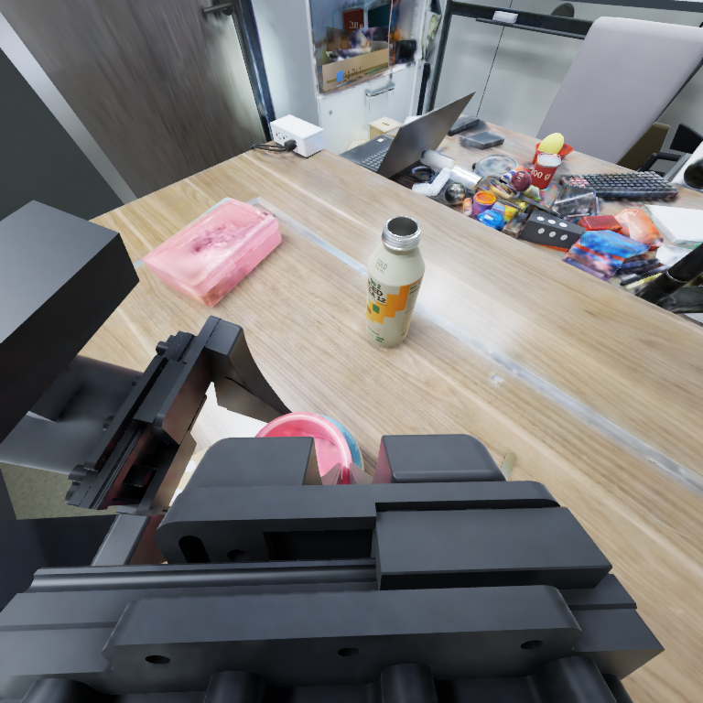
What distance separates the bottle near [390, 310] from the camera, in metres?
Close to 0.323 metres.
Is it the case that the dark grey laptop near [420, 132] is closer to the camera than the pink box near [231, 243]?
no
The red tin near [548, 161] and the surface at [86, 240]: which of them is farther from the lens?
The red tin near [548, 161] is more distant.
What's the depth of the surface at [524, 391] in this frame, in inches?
14.2 inches from the camera.
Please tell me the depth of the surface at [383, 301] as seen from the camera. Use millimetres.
It's about 313 millimetres away.
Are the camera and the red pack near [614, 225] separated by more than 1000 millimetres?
no
